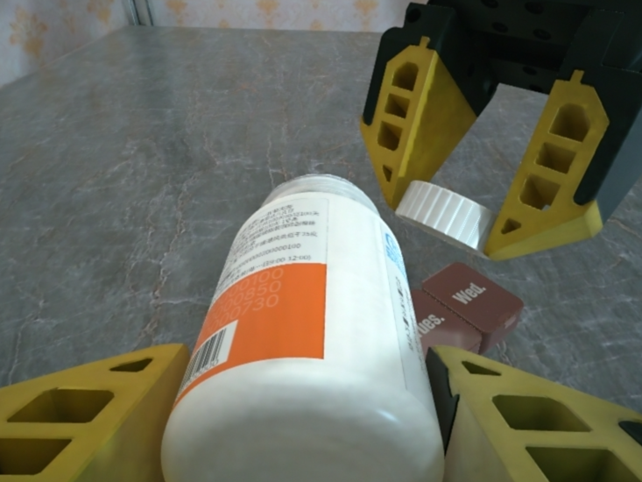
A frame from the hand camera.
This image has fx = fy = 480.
Operator: Please give distance of the point at (x=547, y=288) from the white pill bottle cap at (x=434, y=218).
A: 0.055 m
B: 0.226 m
C: 0.111 m
Robot: C
Operator: Please give distance of the point at (x=25, y=252) from the point at (x=109, y=162).
A: 0.108 m
B: 0.055 m
Robot: A
Operator: Please give distance of the point at (x=347, y=289) from the point at (x=19, y=407).
A: 0.050 m
B: 0.104 m
Robot: A
Operator: Please give distance of the point at (x=461, y=222) from the point at (x=107, y=241).
A: 0.218 m
B: 0.383 m
Robot: A
